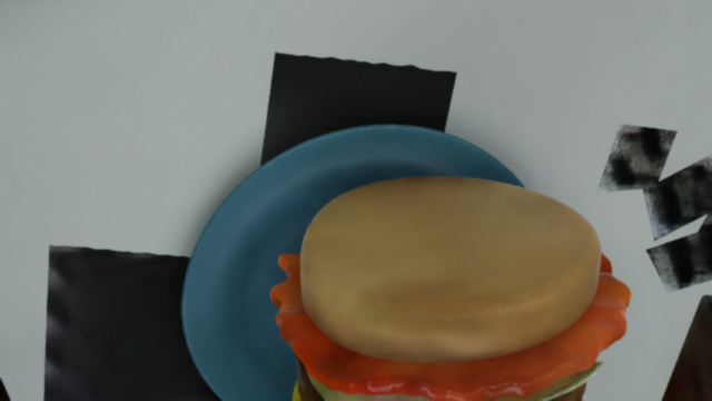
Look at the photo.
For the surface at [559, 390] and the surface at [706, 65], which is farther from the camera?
The surface at [706, 65]
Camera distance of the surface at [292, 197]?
20 cm
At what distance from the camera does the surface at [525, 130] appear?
21 cm
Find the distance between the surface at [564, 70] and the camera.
21 cm
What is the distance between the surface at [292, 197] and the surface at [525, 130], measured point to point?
7 cm
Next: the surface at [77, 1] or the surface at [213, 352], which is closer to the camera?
The surface at [77, 1]
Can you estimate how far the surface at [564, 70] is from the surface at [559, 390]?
9 cm
